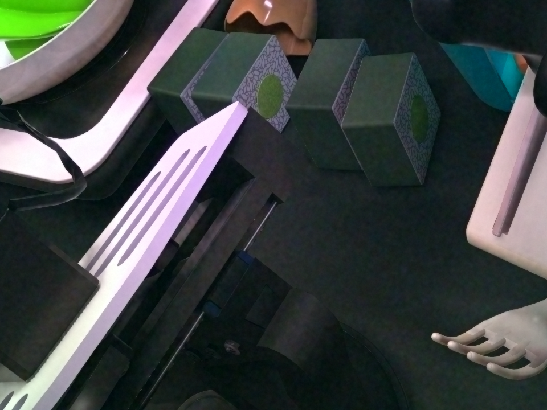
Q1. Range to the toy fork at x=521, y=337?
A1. Approx. 11.8 inches.

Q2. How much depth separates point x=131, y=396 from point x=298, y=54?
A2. Approx. 9.6 inches.

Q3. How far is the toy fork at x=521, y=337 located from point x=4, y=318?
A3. Approx. 5.1 inches.

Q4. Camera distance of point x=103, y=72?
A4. Approx. 20.0 inches.

